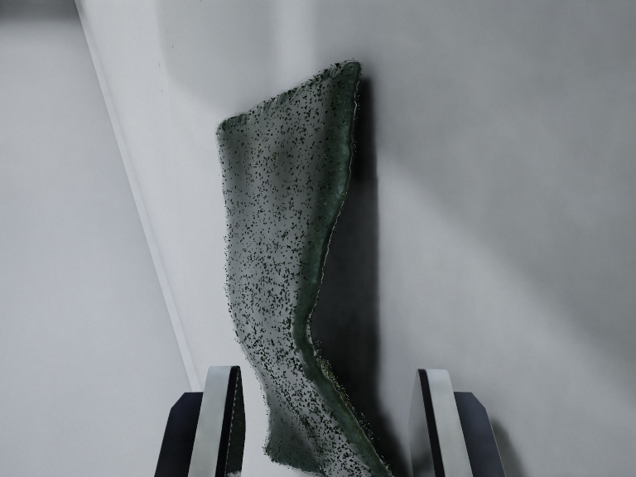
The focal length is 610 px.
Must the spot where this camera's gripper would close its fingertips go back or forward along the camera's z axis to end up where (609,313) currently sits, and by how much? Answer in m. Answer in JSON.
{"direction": "back", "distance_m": 0.032}

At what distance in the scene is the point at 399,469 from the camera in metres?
0.18

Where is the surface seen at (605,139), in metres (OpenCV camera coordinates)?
(0.047, -0.016, 0.099)

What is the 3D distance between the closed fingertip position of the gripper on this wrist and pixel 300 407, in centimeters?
6.2

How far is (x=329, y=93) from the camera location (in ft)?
0.53

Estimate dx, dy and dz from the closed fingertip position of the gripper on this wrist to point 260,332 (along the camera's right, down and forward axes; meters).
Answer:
(-0.022, -0.002, 0.069)

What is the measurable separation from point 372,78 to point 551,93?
6.1 centimetres

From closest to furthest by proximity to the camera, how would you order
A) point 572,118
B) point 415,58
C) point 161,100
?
point 572,118
point 415,58
point 161,100

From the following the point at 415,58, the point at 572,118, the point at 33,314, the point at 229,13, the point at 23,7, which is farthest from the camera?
the point at 23,7

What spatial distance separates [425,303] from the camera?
0.16 metres

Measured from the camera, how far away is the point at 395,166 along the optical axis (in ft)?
0.52

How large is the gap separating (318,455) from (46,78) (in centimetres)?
50.8

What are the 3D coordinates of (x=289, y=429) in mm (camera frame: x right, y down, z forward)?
(-12, 77, 247)

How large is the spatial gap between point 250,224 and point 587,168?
5.54 inches

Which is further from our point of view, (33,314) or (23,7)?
(23,7)

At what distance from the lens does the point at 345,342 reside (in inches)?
7.98

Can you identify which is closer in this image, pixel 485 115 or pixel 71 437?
pixel 485 115

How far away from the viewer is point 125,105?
20.43 inches

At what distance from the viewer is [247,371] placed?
0.32 metres

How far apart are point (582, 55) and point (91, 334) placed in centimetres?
41.9

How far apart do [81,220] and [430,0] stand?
43.4 centimetres

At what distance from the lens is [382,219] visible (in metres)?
0.17

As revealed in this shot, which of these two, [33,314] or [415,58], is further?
[33,314]

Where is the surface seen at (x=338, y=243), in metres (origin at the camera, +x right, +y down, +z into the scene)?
(0.006, 0.002, 0.195)

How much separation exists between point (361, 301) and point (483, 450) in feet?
0.25

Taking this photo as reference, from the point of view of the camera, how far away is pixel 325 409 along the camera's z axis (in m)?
0.16

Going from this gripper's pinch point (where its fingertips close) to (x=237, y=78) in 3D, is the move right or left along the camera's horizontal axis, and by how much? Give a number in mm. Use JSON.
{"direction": "left", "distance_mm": 36}
